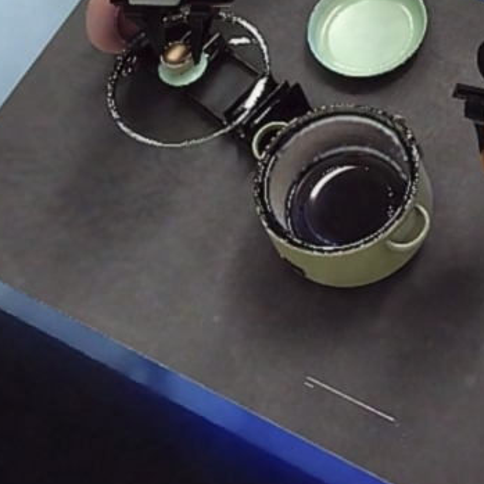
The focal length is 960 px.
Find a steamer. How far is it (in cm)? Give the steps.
Pixel: (352, 215)
Endpoints: (324, 106), (361, 285)
Size in the image = √((361 - 324)² + (285 - 106)²) = 183 px
Physical size ≈ 26.6 cm
Distance = focal length · physical size / size in the image = 960 · 26.6 / 183 = 139.5 cm
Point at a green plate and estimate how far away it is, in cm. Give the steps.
Pixel: (358, 36)
Endpoints: (307, 26), (425, 26)
Size in the image = 425 - 307 = 118 px
Physical size ≈ 19.6 cm
Distance = focal length · physical size / size in the image = 960 · 19.6 / 118 = 159.5 cm
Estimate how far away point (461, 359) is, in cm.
135.0
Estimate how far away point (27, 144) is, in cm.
163.3
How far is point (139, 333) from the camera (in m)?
1.46
